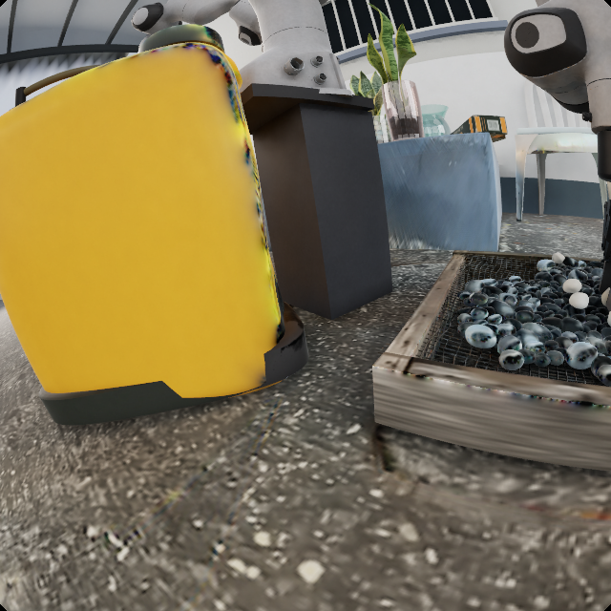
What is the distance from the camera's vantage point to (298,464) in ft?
0.644

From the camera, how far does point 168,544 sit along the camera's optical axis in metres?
0.134

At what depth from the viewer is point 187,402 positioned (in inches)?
10.63

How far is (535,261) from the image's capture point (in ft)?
1.233

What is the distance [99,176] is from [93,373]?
7.38 inches

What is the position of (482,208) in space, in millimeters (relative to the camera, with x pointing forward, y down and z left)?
(605, -237, -433)

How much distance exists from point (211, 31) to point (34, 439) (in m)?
0.514

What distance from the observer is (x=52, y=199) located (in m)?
0.176

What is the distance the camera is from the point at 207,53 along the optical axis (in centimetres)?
17.8

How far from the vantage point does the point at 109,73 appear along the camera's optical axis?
6.03 inches

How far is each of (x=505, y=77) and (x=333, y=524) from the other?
6.574 feet

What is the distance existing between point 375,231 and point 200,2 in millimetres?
936

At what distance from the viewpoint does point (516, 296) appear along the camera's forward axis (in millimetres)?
259

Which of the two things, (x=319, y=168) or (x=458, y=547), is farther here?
(x=319, y=168)

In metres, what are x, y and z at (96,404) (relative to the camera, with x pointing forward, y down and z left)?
(0.243, 0.104, 0.219)

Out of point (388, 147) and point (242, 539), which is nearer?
point (242, 539)

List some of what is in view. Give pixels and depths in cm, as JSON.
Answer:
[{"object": "yellow container", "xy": [122, 181], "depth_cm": 19.0}, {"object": "wooden mesh tray", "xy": [570, 424], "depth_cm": 11.5}, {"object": "white plastic chair", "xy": [578, 136], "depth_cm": 67.3}, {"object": "pinkish-brown glass vase", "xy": [398, 114], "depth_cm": 67.1}]

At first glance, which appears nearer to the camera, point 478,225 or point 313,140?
point 313,140
